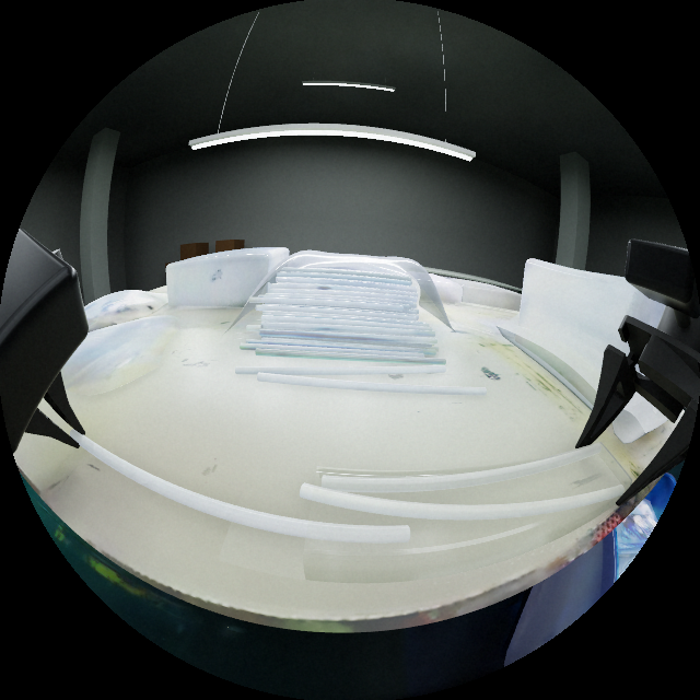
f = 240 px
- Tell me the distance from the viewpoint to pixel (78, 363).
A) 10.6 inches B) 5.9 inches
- B
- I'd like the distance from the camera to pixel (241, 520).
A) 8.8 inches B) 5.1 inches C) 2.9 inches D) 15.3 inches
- C
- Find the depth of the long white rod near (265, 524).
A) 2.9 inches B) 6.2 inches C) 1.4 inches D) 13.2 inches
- A
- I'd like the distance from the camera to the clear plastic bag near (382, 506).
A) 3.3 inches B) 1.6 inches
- A
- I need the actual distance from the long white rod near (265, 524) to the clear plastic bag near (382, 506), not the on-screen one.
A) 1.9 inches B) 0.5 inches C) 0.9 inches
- A
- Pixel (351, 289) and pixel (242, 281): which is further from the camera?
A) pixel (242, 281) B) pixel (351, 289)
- A
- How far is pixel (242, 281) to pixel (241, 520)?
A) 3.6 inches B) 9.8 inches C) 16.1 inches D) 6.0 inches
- C
